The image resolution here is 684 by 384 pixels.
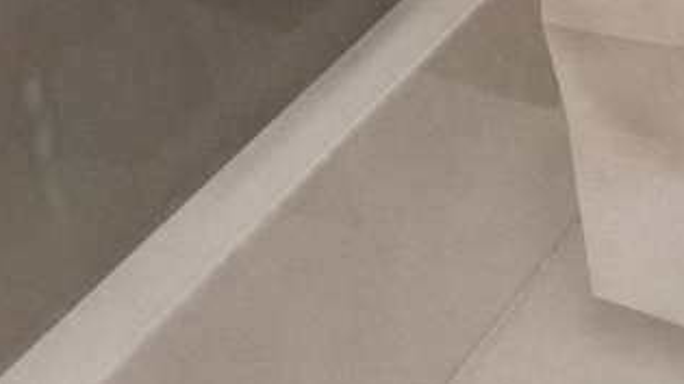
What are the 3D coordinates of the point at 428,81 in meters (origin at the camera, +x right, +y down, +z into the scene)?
(0.021, -0.027, 0.409)

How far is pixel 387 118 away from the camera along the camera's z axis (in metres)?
0.396

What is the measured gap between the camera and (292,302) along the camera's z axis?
1.247ft

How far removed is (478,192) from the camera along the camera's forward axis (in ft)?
1.458

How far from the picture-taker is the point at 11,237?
327mm

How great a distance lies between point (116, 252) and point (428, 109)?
0.095 metres

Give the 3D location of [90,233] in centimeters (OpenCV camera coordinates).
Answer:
(-5.1, 0.8, 34.6)

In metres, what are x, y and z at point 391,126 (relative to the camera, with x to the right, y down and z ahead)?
(0.012, -0.015, 0.399)

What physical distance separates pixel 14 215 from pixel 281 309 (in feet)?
0.241

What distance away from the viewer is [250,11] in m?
0.374

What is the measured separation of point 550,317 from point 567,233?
0.037 metres

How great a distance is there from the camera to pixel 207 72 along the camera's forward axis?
36.7cm

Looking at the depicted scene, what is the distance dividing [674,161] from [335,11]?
88mm

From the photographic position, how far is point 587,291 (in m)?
0.478

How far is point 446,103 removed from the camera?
41.8 centimetres

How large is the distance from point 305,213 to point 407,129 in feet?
0.140

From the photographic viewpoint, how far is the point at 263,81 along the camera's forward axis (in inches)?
15.15
